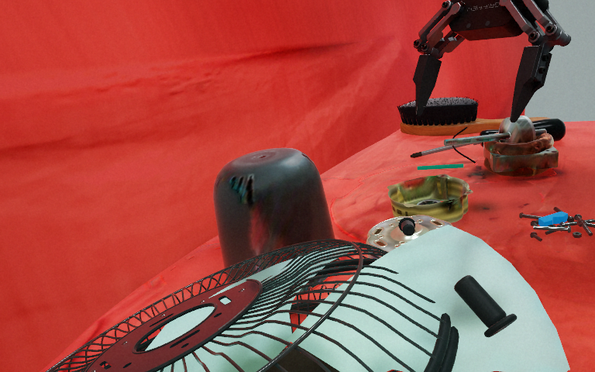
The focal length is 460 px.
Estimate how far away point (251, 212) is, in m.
0.382
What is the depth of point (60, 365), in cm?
26.9
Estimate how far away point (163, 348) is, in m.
0.218
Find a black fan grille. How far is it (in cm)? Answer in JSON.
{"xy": [123, 353], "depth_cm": 23.9}
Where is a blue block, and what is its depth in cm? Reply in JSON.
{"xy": [541, 222], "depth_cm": 42.4}
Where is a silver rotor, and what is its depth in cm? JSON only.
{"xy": [523, 129], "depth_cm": 53.1}
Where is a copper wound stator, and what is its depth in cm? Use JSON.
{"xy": [514, 166], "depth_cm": 53.3}
